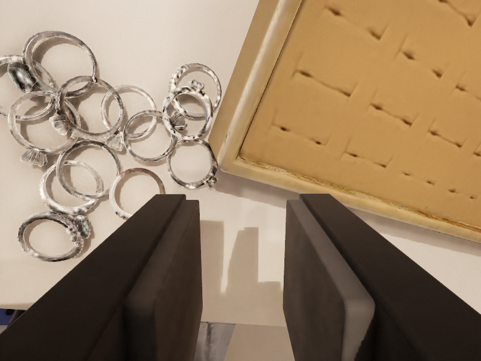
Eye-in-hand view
Up or down from the gripper's aim in the wrist cam: how far to the surface at 406,67? Answer in a sentence.
=> It's 4.7 cm up.
The surface at 408,106 vs. the silver solitaire ring near 113,142 — which is nearer the gripper? Answer in a sentence.
=> The silver solitaire ring near 113,142 is closer.
Is the gripper's aim off the silver ring near 124,214 by no more than 3 cm?
=> Nope
Report the depth value at the silver ring near 124,214. Tell me briefly.
=> About 11.1 cm from the camera.
how much do we translate the arm in the plane at right angles to the fingers to target the surface at 423,29
Answer in a sentence.
=> You'd go 6.4 cm right and 5.9 cm up.
How far ahead of the fingertips is the surface at 406,67, measured along the gripper's pointing direction? Tell me briefly.
=> About 5.4 cm.
Range to the surface at 423,29? Tell me briefly.
=> Estimated at 10.4 cm.
